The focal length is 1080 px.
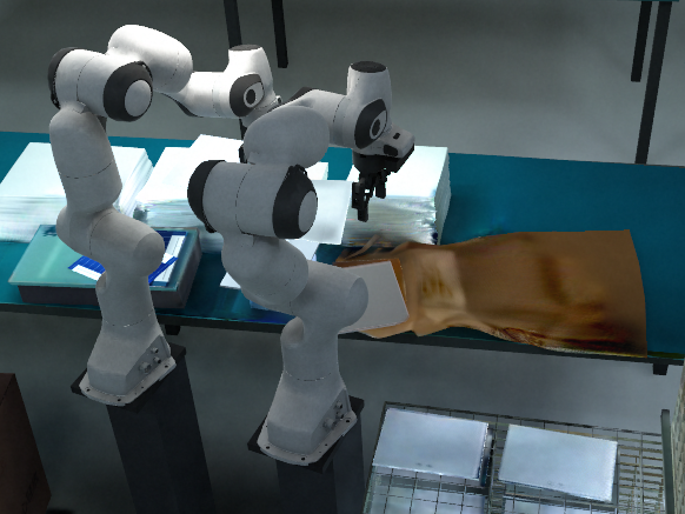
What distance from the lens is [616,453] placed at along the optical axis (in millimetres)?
2338

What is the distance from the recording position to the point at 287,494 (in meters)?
2.360

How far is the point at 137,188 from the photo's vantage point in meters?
2.843

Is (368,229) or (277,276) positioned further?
(368,229)

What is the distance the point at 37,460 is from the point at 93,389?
0.736 metres

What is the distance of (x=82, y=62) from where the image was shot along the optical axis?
78.96 inches

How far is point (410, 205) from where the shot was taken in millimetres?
2614

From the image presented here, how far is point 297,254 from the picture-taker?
187.4cm

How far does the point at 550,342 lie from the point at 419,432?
13.91 inches

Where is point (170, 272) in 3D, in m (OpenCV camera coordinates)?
(-0.403, 0.036, 2.525)

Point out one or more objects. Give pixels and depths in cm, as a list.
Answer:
- white sheet (411, 441): 239.5 cm
- brown wavy sheet (531, 291): 252.8 cm
- pale green rectangular block (47, 253): 261.1 cm

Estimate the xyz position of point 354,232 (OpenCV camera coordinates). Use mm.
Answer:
(30, -60, 2671)

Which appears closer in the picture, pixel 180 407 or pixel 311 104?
pixel 311 104

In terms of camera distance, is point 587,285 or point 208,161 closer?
point 208,161

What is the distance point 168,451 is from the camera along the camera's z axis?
2489 mm

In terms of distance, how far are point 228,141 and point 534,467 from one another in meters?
1.173

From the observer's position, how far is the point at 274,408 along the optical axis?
2.157 meters

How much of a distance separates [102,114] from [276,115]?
1.344ft
